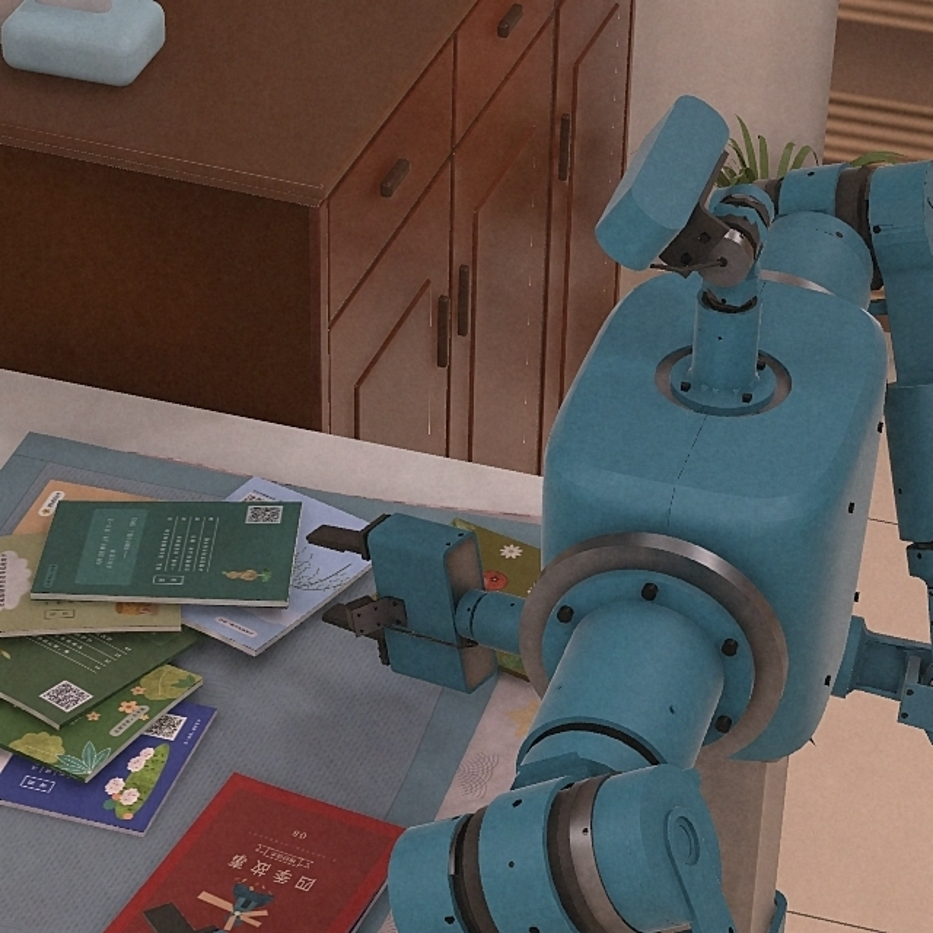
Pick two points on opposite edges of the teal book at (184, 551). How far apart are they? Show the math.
Actual size ≈ 22.9 cm
Edge pixels: (43, 546), (294, 555)
Size in the image = √((294 − 43)² + (555 − 546)²) = 251 px
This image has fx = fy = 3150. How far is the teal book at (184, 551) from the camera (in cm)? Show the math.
Depth = focal length × actual size / size in the image = 3150 × 22.9 / 251 = 287.4 cm
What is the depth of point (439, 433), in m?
3.599
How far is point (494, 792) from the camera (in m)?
2.651
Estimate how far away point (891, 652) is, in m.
2.539
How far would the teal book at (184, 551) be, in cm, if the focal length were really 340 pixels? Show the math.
Depth = focal length × actual size / size in the image = 340 × 22.9 / 251 = 31.0 cm
